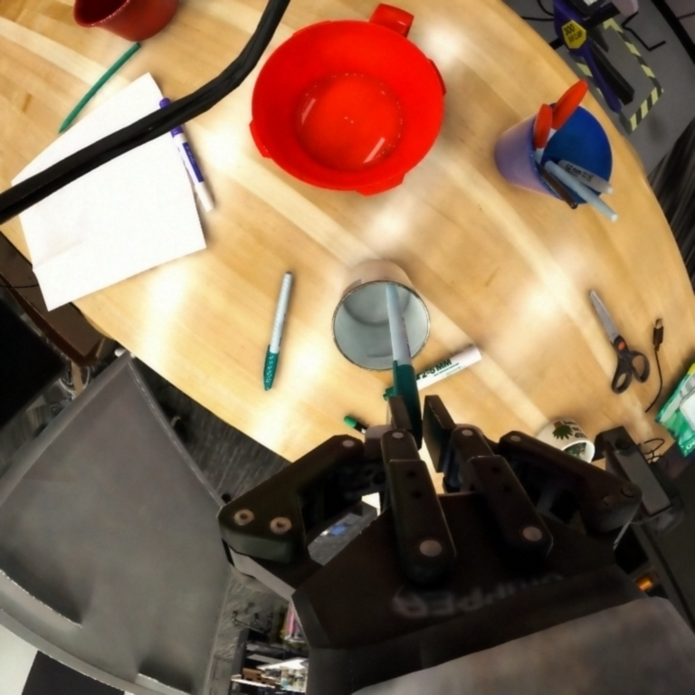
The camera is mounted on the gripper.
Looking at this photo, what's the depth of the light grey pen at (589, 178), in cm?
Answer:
18.0
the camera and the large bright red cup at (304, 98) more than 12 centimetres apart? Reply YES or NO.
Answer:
YES
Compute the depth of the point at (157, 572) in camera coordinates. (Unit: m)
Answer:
0.990
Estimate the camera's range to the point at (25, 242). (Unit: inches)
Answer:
12.1
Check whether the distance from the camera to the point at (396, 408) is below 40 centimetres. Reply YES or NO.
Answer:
YES
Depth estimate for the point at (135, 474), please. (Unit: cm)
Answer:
108.3
